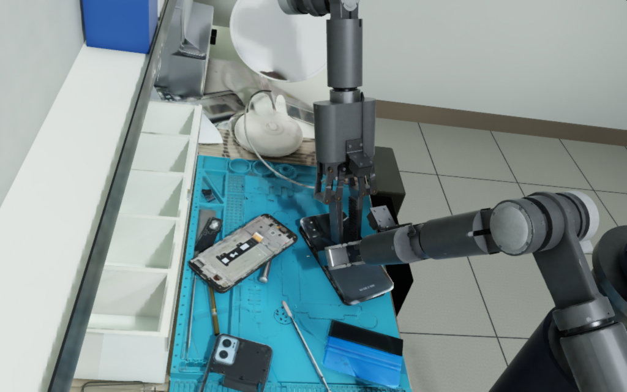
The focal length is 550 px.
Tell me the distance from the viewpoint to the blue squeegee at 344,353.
That's 28.2 inches.

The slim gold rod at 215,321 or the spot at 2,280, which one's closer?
The spot at 2,280 is nearer.

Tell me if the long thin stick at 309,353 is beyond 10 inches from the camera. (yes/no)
Yes

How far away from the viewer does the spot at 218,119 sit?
41.2 inches or so.

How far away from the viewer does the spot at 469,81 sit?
The camera is 98.5 inches from the spot at 469,81.

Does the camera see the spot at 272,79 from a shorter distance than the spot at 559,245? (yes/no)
No

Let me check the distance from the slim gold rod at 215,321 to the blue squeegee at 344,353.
They're about 6.7 inches apart.

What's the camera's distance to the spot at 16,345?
I'd say 17.0 inches.

